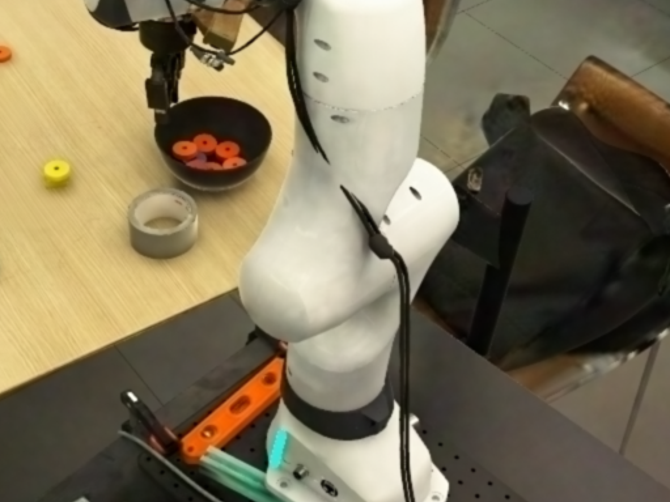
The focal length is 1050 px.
1. What is the depth value of point (51, 118)? Answer in feet.
5.3 ft
2. How far into the scene is the black bowl at (237, 113), counting from the camera? Answer in feet.
5.2 ft
3. does point (170, 96) sit further than 2 ft away from the lens
Return a boolean.
true
4. Nearer to camera: point (84, 252), or point (64, 94)?
point (84, 252)
5. Which of point (216, 249) or point (21, 68) is the shorter distance from the camera?
point (216, 249)
6. I need the actual distance from point (21, 68) to the black bowl at (237, 113), not the on-screen one. Answer in feet.
1.3 ft
7. How much distance lies between point (84, 252) and point (11, 126), point to point? Answer in feet.
1.0 ft
